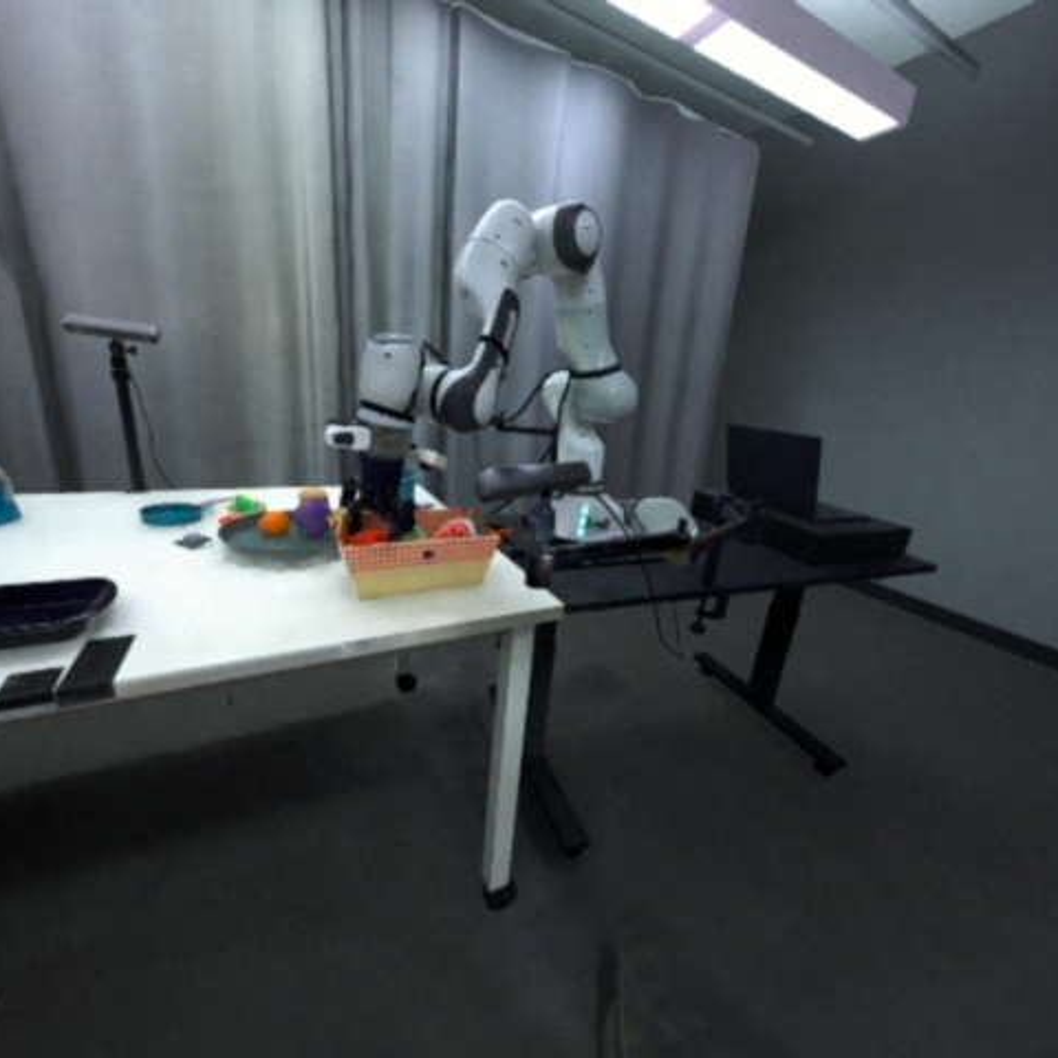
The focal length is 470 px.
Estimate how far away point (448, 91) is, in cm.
171.5
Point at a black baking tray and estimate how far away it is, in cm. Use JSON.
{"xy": [14, 613], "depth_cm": 63.8}
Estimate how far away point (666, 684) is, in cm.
192.1
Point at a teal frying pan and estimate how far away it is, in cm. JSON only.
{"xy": [168, 510], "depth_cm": 107.5}
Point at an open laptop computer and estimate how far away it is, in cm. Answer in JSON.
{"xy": [794, 486], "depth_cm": 130.8}
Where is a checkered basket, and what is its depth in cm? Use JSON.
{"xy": [404, 565], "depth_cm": 76.5}
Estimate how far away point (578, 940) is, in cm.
100.4
